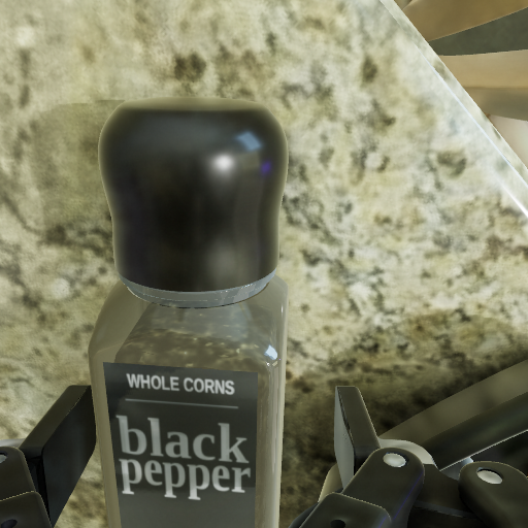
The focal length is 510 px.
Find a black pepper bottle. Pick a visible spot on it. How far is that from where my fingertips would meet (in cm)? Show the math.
Where the fingertips would meet: at (217, 401), depth: about 16.5 cm
Black pepper bottle: at (193, 392), depth: about 13.3 cm
Forward = object depth - fingertip depth = 13.3 - 16.5 = -3.2 cm
Right of the fingertips: about -0.3 cm
Down from the fingertips: about -1.1 cm
Straight-line distance = sqrt(forward^2 + right^2 + down^2) = sqrt((-3.2)^2 + (-0.3)^2 + (-1.1)^2) = 3.4 cm
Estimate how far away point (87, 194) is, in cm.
17.1
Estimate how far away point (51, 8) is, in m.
0.15
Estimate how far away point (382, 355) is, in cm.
18.5
